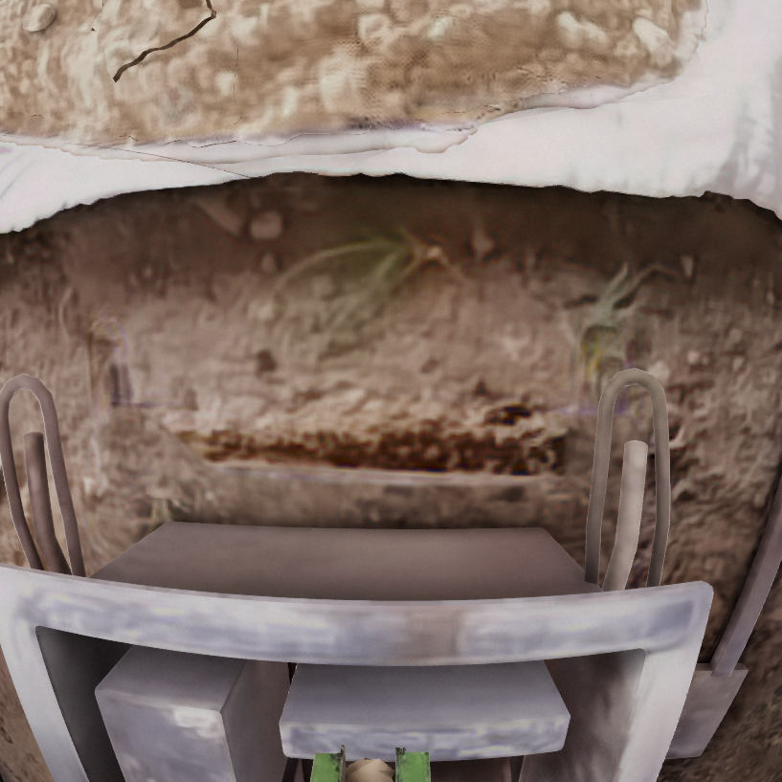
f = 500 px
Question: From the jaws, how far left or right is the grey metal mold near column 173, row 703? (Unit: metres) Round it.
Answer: left by 0.06

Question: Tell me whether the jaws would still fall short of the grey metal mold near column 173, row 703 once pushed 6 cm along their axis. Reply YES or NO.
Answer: NO

